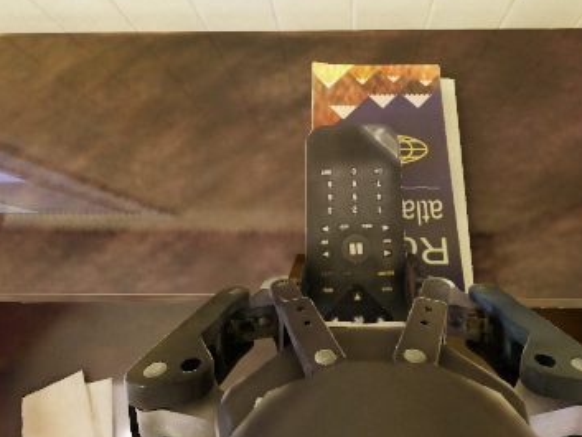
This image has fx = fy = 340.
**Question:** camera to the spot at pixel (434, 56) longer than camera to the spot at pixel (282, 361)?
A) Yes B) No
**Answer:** A)

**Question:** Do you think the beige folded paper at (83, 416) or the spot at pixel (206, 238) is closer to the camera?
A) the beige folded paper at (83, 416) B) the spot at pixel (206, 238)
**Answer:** B)

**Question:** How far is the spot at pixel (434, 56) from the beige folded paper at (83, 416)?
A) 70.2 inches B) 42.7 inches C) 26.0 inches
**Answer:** C)

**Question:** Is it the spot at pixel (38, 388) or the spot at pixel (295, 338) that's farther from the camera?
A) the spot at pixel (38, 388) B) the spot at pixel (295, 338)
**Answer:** A)

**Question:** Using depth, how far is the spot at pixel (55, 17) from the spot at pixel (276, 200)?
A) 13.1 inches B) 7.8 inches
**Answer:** A)

